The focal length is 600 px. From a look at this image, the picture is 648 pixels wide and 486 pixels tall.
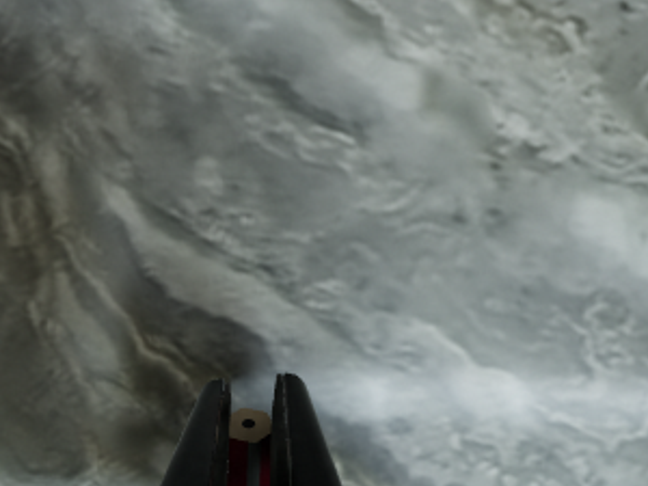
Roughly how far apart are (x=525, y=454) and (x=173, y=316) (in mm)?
73

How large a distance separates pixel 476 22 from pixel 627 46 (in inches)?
1.03

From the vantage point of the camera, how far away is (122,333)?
0.377ft

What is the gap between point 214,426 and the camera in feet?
0.29

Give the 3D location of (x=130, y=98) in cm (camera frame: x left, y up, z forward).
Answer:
(3.5, 2.6, 10.3)

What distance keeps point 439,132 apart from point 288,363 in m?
0.05

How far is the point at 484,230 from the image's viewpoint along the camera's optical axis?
0.377ft

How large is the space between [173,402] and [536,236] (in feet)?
0.25

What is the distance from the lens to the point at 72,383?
117 millimetres

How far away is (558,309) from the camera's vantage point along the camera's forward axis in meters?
0.12

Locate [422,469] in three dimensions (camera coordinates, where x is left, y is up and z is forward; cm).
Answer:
(-1.8, -4.3, 12.7)

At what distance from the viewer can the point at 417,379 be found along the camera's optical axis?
0.400 feet

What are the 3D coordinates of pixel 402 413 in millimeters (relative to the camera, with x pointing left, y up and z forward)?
(-14, -32, 124)

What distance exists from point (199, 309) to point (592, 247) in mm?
73

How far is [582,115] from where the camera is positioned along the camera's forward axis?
0.11 m

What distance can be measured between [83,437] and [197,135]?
65 millimetres

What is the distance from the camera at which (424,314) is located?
4.66 inches

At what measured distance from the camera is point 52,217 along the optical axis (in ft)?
0.35
